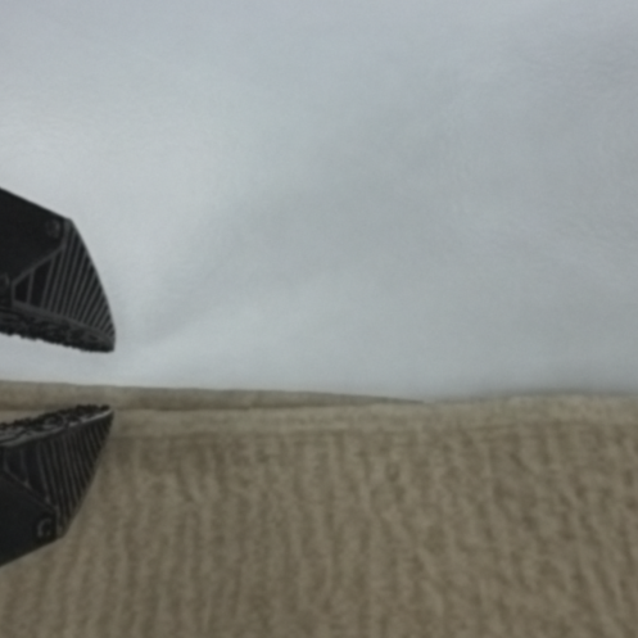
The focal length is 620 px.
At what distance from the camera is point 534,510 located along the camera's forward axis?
17.1cm

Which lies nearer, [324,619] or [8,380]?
[324,619]

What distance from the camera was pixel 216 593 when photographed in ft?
0.567

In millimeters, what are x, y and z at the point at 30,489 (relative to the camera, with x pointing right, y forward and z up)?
(-64, 139, -38)

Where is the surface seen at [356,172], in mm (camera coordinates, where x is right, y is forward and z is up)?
(14, 231, 54)

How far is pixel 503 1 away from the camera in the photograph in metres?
0.253

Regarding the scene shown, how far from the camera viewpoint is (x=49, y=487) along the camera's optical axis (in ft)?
0.485

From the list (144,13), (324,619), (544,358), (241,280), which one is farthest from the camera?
(144,13)

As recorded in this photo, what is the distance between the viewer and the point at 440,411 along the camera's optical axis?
0.189m

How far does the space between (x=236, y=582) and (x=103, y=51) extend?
21.9cm

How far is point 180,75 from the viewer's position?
0.257 meters

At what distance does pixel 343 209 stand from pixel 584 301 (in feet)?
0.292

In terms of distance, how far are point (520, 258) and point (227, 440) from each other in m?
0.115

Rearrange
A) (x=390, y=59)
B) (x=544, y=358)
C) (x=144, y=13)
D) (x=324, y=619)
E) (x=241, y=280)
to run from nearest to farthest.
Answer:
1. (x=324, y=619)
2. (x=544, y=358)
3. (x=241, y=280)
4. (x=390, y=59)
5. (x=144, y=13)

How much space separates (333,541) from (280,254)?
0.326 feet

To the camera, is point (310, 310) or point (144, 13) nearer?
point (310, 310)

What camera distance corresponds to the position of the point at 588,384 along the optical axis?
19.2 centimetres

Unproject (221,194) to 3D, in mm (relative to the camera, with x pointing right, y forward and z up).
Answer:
(-36, 234, 46)

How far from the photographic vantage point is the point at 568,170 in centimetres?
22.1

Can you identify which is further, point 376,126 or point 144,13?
point 144,13

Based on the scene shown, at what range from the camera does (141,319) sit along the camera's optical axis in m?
0.219

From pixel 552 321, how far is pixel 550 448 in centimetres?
4.5

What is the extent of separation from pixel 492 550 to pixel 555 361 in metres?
0.064
